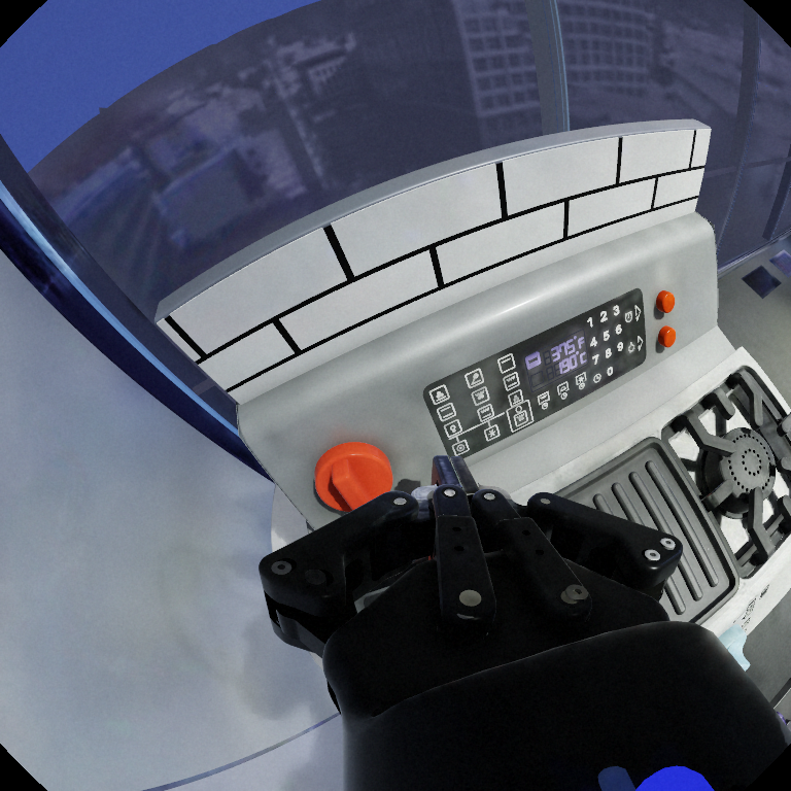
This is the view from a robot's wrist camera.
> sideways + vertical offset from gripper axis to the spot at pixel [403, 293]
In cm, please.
Shift 2.1 centimetres to the left and 8.4 centimetres up.
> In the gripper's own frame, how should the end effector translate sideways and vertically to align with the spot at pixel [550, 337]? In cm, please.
In the end effector's frame, pointing the fingers straight at the spot at pixel [550, 337] calls for a shift of 6.3 centimetres to the right and 6.3 centimetres up.
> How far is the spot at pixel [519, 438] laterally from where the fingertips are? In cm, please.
Looks like 5.4 centimetres to the right.
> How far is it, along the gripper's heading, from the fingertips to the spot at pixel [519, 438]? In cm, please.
4.7 centimetres along the approach axis.
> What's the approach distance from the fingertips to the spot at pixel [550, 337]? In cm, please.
About 3.4 centimetres.
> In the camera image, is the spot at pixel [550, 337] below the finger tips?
No.
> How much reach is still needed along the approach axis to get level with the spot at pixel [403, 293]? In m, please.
Roughly 0.026 metres ahead of the tips.
